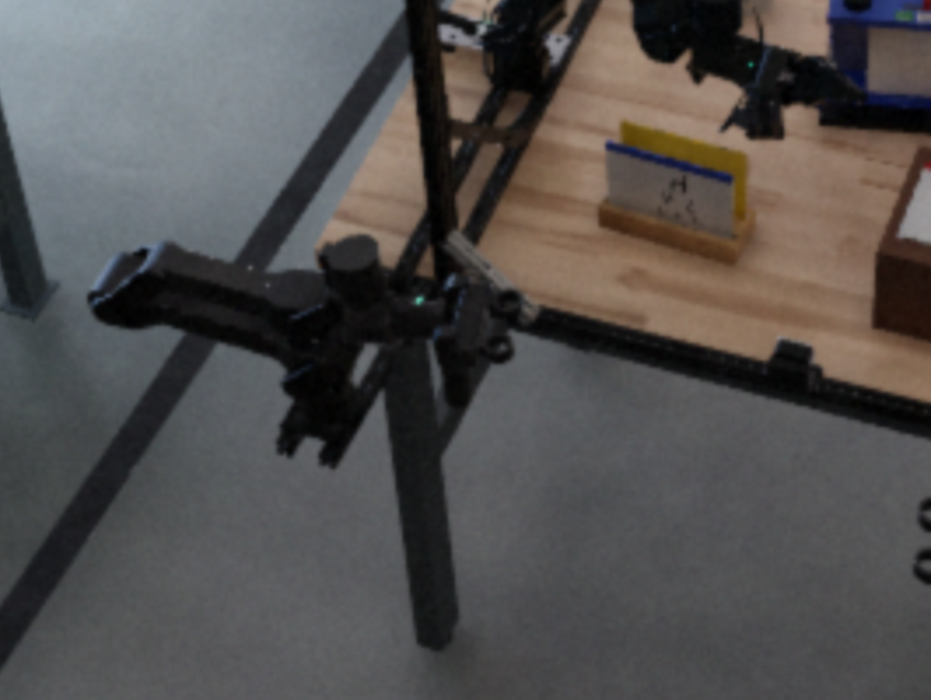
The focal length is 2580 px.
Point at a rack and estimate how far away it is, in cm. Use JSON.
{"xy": [736, 239], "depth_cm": 307.0}
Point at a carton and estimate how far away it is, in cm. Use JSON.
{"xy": [929, 278], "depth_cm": 289.7}
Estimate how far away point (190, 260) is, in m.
2.883
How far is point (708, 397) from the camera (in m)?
4.075
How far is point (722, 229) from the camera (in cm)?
307.3
